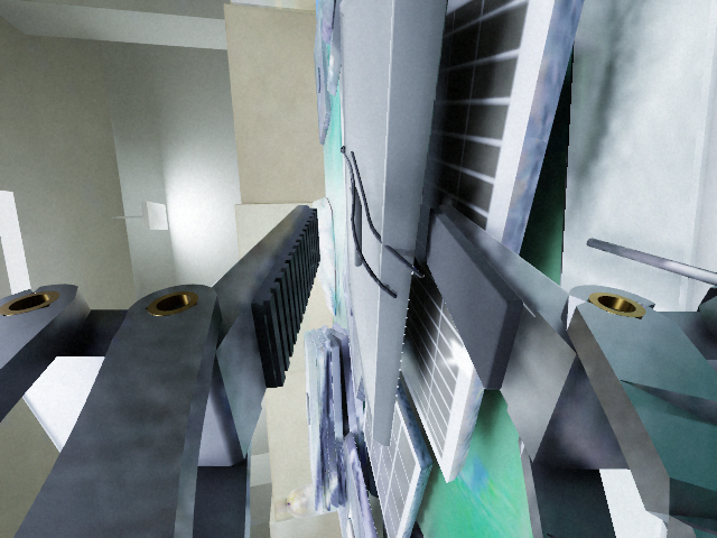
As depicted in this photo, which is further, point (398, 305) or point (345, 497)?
point (345, 497)

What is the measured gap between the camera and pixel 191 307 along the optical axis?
1.55 inches

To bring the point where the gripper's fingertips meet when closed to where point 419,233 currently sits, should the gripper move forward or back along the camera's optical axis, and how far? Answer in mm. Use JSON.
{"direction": "forward", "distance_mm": 45}

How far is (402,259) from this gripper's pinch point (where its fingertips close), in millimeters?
16

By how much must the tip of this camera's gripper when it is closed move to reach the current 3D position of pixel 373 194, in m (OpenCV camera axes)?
(0.001, -0.018, 0.015)

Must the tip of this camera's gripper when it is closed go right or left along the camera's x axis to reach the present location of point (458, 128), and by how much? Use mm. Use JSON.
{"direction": "right", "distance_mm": 30}

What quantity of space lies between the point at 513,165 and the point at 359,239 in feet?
0.350

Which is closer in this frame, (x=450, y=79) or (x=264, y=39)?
(x=450, y=79)

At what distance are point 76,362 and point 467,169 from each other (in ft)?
0.358

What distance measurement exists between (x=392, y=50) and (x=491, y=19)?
3.5 cm

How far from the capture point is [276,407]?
1.634m

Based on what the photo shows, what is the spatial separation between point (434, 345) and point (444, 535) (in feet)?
0.584

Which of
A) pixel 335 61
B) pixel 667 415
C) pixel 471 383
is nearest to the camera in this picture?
pixel 667 415

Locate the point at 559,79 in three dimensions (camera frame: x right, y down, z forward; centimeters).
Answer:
(5.0, -4.7, 7.5)

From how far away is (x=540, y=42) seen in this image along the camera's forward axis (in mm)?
69

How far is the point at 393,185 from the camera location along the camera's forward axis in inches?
3.67

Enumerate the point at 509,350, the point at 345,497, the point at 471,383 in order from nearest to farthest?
the point at 509,350 < the point at 471,383 < the point at 345,497

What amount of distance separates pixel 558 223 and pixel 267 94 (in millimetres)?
1633

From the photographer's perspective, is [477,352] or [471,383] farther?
[471,383]

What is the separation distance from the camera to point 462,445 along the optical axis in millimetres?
141

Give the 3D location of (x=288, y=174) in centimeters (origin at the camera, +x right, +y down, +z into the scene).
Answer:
(-34.6, -46.8, 150.1)

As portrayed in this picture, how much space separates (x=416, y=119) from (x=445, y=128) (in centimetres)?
4.4

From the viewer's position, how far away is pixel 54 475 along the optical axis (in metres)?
0.021

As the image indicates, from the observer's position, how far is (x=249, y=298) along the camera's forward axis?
0.051m

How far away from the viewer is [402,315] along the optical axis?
12.4 cm

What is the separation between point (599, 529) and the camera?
40 mm

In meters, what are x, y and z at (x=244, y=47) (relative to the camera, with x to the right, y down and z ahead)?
(-0.522, -1.016, 1.393)
